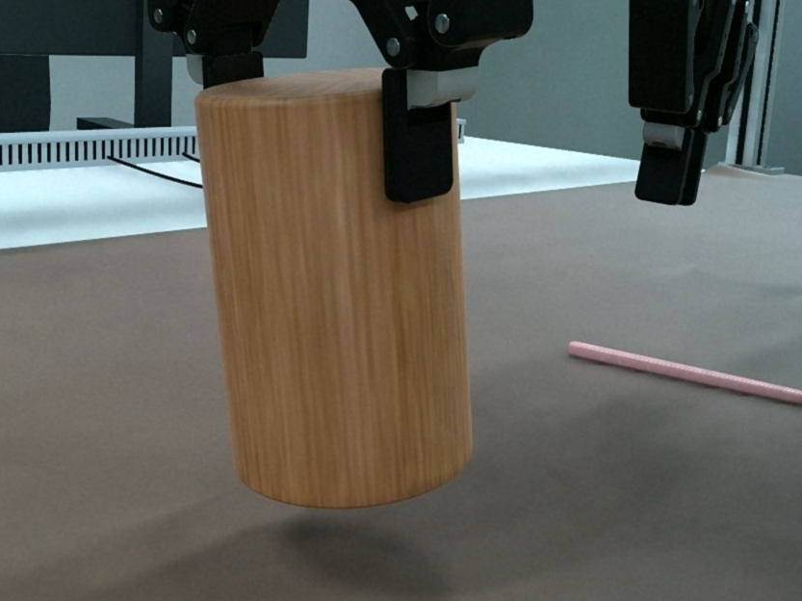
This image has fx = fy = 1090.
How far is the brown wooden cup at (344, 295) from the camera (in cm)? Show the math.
Actual size ≈ 13.3 cm
Opposite edges: (321, 71), (367, 507)
Size in the image = sqrt((367 - 321)^2 + (507 - 71)^2) = 438 px
Depth = focal length * actual size / size in the image = 1090 * 13.3 / 438 = 33.1 cm
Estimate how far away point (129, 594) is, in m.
0.343
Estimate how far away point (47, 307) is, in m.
0.667
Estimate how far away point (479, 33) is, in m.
0.275
